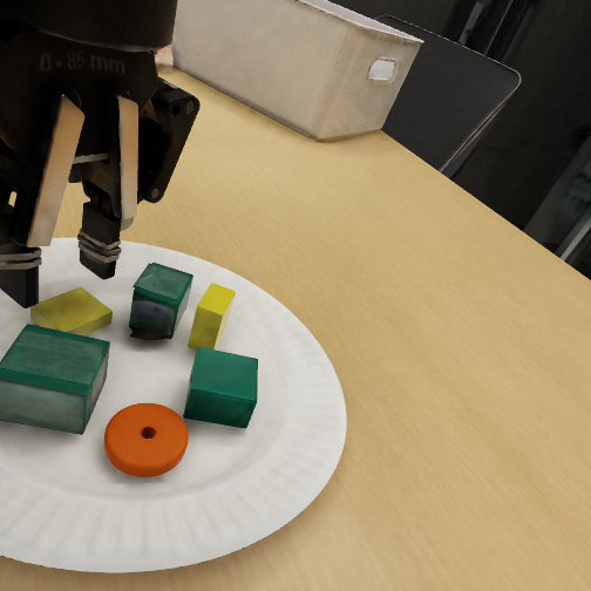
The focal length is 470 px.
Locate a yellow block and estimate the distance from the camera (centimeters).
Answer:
[212,304], 26.8 centimeters

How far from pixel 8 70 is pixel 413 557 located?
259mm

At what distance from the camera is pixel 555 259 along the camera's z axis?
64.3 cm

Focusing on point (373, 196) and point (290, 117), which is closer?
point (373, 196)

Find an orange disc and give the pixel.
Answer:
(163, 450)

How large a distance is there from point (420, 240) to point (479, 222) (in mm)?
175

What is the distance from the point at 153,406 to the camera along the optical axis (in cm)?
22.6

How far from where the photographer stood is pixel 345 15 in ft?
3.009

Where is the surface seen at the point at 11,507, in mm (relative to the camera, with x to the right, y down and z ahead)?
(-101, 76, 162)

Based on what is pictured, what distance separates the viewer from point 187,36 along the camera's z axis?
0.778 meters

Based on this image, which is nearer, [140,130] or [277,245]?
[140,130]

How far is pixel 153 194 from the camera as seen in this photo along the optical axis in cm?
25.4

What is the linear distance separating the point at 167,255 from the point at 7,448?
167 mm

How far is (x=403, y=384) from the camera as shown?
322 mm

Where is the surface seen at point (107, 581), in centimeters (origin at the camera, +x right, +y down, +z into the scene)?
(-7.1, 10.7, 16.9)

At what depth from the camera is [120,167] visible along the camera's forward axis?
0.720ft

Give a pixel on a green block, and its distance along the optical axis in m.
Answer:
(51,388), 0.194 m

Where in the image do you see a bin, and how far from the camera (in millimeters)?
[279,61], 709 millimeters

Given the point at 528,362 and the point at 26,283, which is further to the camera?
the point at 528,362

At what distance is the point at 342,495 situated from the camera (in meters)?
0.233

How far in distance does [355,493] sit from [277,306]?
137mm
